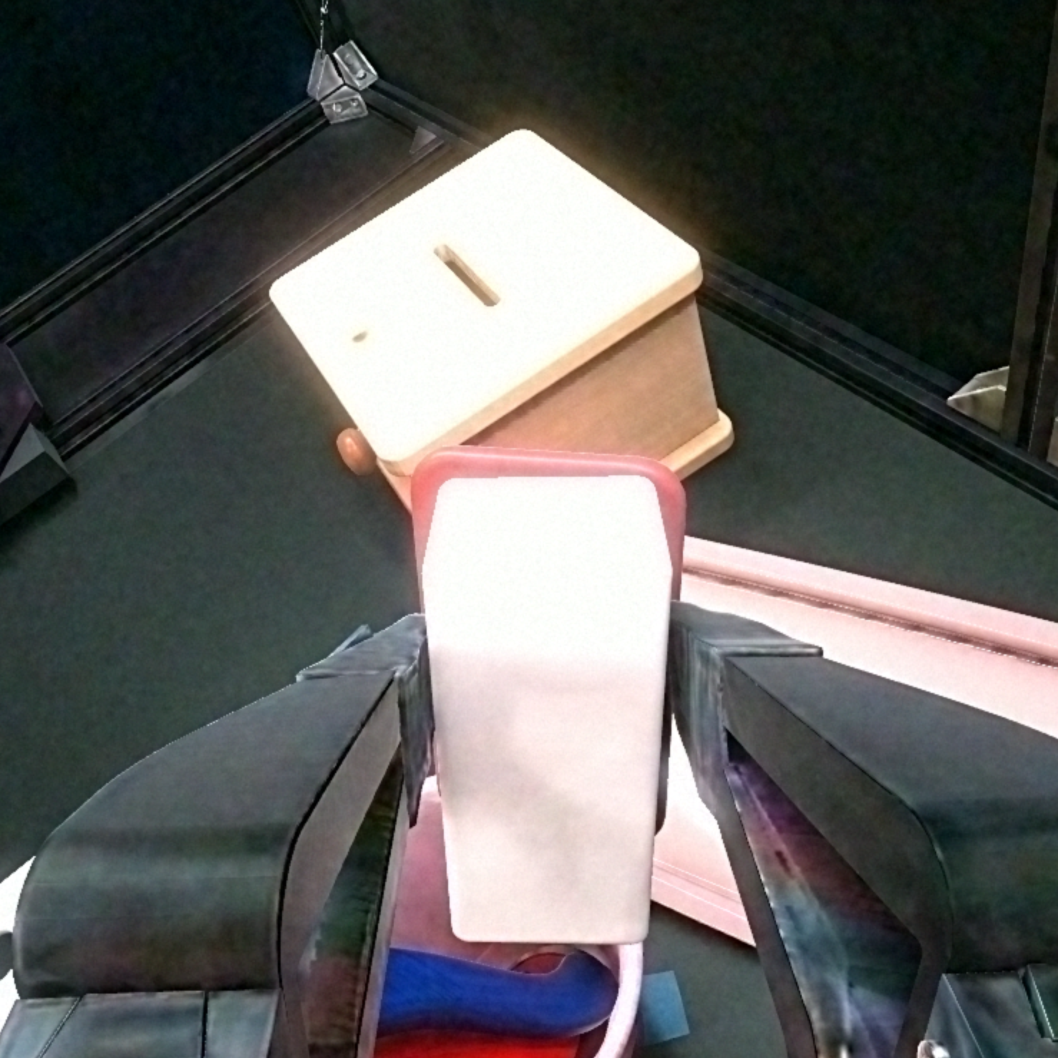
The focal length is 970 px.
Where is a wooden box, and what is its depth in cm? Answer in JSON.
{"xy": [526, 331], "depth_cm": 38.6}
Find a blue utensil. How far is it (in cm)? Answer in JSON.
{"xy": [586, 1002], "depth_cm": 31.5}
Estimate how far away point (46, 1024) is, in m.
0.07
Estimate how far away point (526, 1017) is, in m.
0.29
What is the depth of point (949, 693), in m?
0.36
